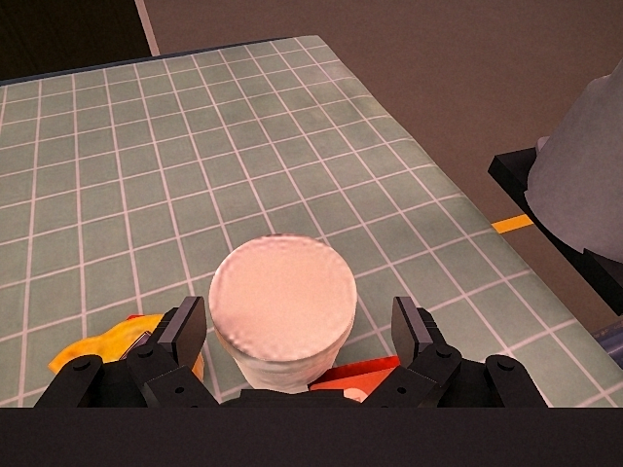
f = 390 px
point (601, 213) lateral position vs fingertips	right: 221 mm
point (601, 150) lateral position vs fingertips	right: 213 mm
point (244, 287) lateral position vs fingertips	left: 29 mm
jaw tips to point (601, 213) forward along the approach axis	116 mm
